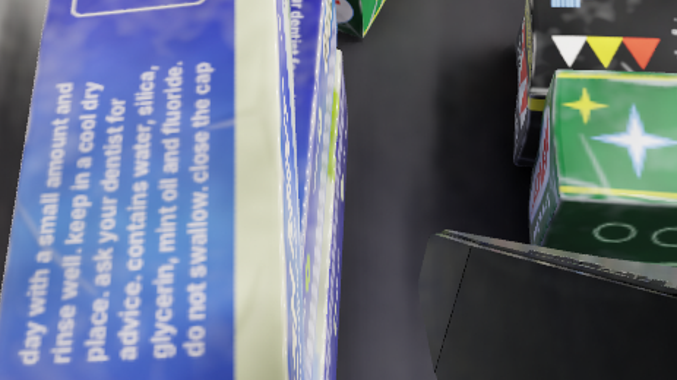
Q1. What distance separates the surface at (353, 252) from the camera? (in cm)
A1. 26.4 centimeters.

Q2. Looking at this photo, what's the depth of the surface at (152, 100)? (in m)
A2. 0.164 meters.

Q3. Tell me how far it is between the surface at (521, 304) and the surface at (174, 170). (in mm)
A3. 79 millimeters.

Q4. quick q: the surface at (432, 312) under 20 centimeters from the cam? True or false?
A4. True.

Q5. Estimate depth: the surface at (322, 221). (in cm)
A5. 22.4 centimeters.

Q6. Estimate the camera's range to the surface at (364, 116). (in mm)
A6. 288 millimeters.

